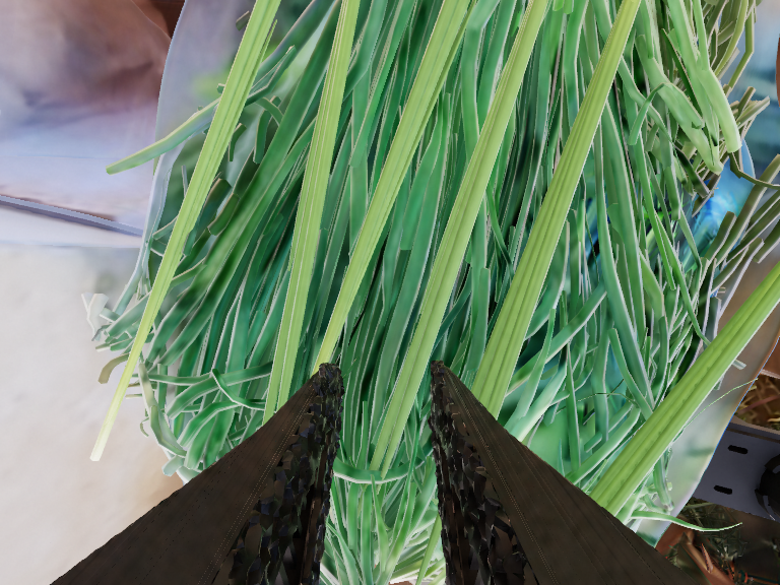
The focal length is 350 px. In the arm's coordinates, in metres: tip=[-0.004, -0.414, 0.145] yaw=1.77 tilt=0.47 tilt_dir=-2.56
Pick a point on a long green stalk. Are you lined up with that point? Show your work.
Long green stalk: pixel (390, 187)
Going straight down, the gripper lands at: (412, 333)
Error right in the picture ≈ -0.008 m
Error up in the picture ≈ 0.065 m
Picture right, in the arm's axes = (cos(yaw), sin(yaw)) = (cos(1.77), sin(1.77)) = (-0.198, 0.980)
Picture up, in the arm's axes = (-sin(yaw), cos(yaw)) = (-0.980, -0.198)
Move = error right × picture right + error up × picture up = -0.008 × (-0.198, 0.980) + 0.065 × (-0.980, -0.198) = (-0.062, -0.021) m
Goal = tip + move = (-0.004, -0.414) + (-0.062, -0.021) = (-0.066, -0.435) m
Length of the move = √((-0.062)² + (-0.021)²) = 0.065 m
Lined up (within 0.02 m)? 0.065 ≥ 0.02, so no
